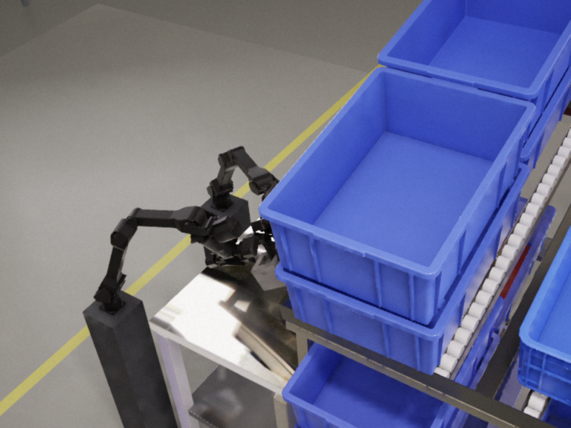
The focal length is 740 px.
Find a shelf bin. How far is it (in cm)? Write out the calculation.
Position in the image: (403, 221)
Opposite edges: (319, 134), (483, 228)
Span in the image = sqrt((483 - 319)**2 + (228 - 134)**2) = 189 px
Actual span ~ 37.2 cm
Distance from the camera = focal length * actual span / span in the image = 740 * 37.2 / 189 = 145.7 cm
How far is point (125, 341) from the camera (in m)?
2.458
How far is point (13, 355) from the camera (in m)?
3.308
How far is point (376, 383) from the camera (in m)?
1.914
